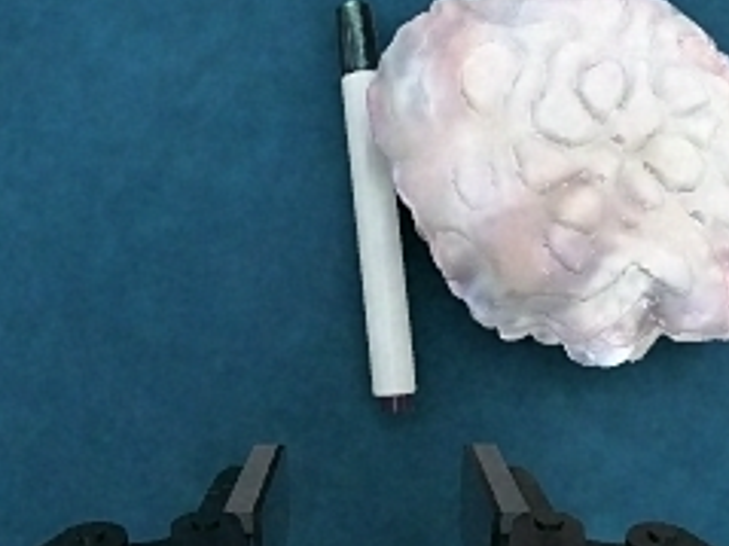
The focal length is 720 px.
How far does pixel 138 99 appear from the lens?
0.833ft

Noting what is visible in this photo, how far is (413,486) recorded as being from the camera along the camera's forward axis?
234mm

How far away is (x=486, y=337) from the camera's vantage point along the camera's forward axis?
0.24 m

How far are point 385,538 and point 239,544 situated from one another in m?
0.14

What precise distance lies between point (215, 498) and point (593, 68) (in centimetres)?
14.8

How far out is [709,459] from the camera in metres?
0.23

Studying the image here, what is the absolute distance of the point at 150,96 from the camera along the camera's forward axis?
0.25m

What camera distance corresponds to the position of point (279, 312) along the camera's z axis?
24.2 centimetres

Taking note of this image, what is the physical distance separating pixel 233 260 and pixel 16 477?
4.48 inches

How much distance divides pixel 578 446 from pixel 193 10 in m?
0.21

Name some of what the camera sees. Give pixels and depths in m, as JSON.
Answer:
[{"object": "white marker", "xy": [382, 199], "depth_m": 0.233}]

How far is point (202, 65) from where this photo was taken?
10.04 inches

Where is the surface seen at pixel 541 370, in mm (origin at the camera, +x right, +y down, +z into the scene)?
(60, 32, 238)

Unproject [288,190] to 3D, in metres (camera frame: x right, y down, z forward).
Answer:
(-0.026, -0.029, 0.248)

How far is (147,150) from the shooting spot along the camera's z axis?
0.25 metres
